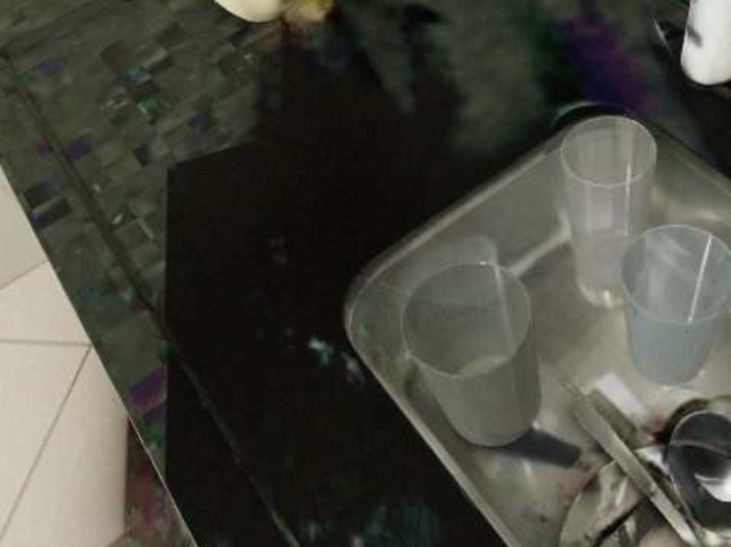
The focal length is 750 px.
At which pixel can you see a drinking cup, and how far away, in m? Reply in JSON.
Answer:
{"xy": [678, 286], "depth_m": 0.581}

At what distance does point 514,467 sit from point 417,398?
0.342 feet

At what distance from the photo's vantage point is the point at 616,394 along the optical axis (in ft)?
1.991

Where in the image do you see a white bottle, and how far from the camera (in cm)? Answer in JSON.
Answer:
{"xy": [702, 38], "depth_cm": 54.2}

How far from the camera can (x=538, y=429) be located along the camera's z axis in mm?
611

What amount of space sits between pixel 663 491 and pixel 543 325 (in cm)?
18.0

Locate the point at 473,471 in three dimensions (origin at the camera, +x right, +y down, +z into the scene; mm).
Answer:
(90, 160, 607)

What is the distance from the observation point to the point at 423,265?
23.81 inches

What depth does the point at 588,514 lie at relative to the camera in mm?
549

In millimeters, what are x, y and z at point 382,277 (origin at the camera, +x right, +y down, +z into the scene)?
(16, 3, 589)

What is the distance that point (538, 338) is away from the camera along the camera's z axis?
0.655 meters

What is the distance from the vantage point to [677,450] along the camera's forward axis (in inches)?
21.50

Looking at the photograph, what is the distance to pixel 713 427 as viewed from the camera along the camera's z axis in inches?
21.15

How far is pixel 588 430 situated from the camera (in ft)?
1.884

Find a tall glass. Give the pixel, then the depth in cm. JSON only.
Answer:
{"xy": [594, 151], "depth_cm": 59.3}
